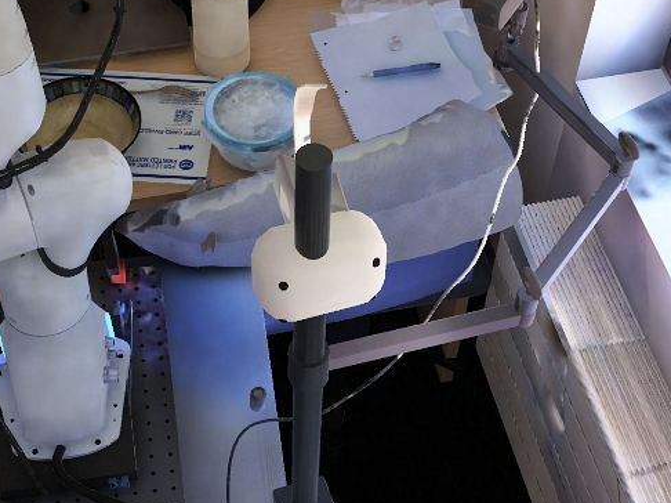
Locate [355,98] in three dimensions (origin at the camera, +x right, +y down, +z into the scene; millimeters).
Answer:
(33, -250, 1999)

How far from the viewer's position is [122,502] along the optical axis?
153.4 cm

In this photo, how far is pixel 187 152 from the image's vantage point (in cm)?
193.7

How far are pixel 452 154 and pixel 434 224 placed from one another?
125mm

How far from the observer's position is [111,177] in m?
1.388

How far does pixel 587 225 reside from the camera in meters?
1.393

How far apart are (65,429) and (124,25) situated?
0.811m

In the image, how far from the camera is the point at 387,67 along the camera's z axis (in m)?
2.050

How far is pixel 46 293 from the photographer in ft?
4.789

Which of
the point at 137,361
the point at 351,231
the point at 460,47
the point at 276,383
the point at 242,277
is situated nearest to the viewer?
the point at 351,231

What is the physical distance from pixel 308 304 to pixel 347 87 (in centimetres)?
91.0

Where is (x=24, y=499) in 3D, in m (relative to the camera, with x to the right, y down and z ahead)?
(-0.398, 0.317, 1.570)

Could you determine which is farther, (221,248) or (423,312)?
(423,312)

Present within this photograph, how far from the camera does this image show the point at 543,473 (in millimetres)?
2137

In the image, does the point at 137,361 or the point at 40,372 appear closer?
the point at 40,372

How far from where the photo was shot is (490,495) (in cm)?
243.5

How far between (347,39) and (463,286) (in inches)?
18.86

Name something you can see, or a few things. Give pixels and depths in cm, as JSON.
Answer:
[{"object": "black cord", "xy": [82, 491], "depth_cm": 152.5}, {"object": "cream water bottle", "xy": [213, 17], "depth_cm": 193.6}]
